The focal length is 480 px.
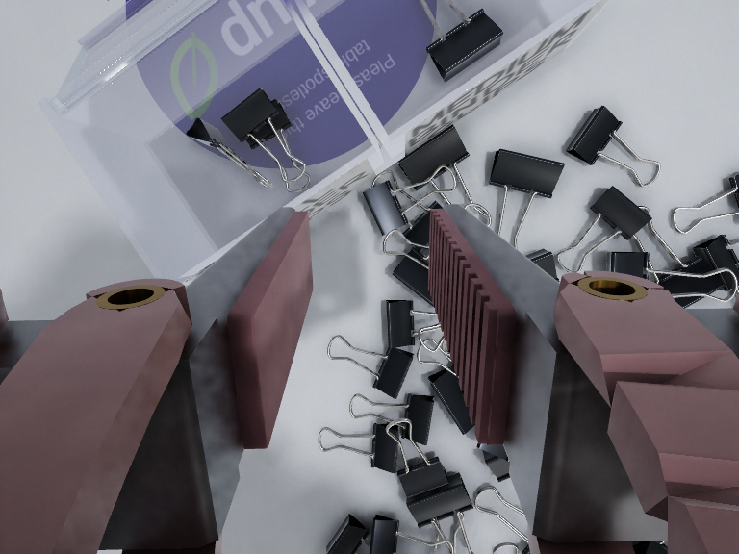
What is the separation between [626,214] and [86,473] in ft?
0.647

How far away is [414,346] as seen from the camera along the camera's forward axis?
7.97 inches

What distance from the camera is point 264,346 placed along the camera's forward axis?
6.1 cm

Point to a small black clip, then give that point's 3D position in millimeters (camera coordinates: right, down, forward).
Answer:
[205,136], at (-66, -56, 191)

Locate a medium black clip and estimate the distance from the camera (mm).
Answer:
(441, 145), 184 mm

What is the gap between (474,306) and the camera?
0.211 feet

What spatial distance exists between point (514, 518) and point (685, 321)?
20.0 centimetres

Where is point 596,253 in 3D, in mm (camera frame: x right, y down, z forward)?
(92, -10, 193)

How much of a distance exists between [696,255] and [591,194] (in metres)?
0.047

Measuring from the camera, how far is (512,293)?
0.058 meters

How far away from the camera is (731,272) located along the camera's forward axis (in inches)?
6.90

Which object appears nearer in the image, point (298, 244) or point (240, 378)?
point (240, 378)

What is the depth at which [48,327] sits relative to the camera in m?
0.039

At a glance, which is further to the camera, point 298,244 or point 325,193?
point 325,193

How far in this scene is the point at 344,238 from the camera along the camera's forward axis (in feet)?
0.656

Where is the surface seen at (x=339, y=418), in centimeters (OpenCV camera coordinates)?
(-1.3, 6.2, 20.8)

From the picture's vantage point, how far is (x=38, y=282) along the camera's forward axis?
212 millimetres

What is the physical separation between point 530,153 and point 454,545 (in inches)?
6.62

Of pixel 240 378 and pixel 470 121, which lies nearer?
pixel 240 378
